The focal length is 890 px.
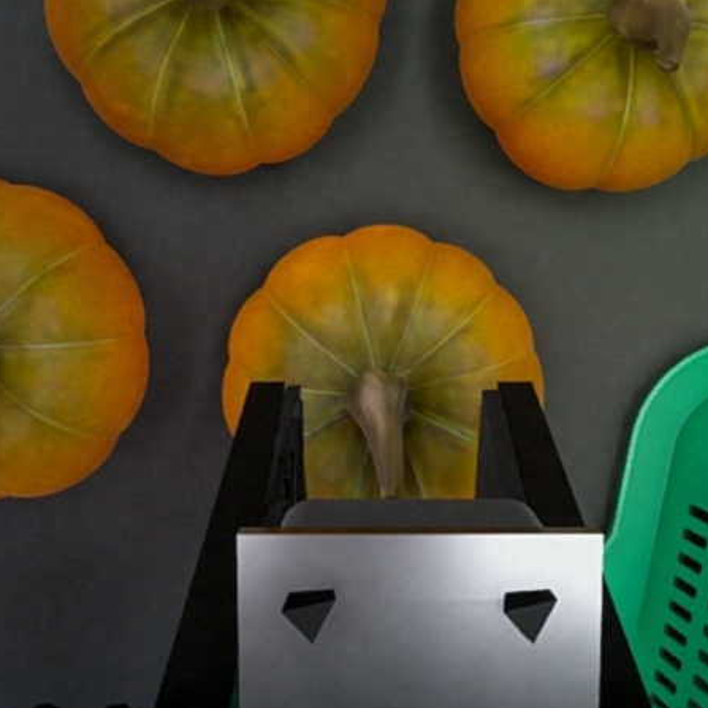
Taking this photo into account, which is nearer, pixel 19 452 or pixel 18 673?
pixel 19 452

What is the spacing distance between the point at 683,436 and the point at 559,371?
4.0cm

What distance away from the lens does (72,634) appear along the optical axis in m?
0.27

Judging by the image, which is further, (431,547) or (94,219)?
(94,219)

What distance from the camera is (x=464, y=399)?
0.677 ft

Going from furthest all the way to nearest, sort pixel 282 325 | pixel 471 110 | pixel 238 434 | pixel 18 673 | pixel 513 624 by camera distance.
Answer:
pixel 18 673 → pixel 471 110 → pixel 282 325 → pixel 238 434 → pixel 513 624

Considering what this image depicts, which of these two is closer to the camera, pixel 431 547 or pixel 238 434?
pixel 431 547

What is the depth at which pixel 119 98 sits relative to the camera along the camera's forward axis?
0.21m

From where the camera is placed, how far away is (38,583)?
0.27 metres

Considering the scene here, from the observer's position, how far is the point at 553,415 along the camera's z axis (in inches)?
10.22

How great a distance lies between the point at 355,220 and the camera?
0.25 m

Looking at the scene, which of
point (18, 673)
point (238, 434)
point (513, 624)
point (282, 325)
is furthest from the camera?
point (18, 673)

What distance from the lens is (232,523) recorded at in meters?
0.13

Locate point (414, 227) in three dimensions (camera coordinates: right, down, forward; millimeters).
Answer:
(17, -36, 254)

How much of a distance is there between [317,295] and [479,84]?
64 millimetres

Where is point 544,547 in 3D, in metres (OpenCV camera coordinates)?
(0.014, 0.014, 0.065)

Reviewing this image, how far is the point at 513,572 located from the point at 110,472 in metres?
0.22

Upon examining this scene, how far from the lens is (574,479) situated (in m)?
0.26

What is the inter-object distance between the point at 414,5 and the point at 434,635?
0.22 m

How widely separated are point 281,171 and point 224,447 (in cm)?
8.1

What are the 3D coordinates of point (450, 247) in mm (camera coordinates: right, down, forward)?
(24, -26, 220)

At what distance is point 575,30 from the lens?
0.658 feet

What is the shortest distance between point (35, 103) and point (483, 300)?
5.44 inches
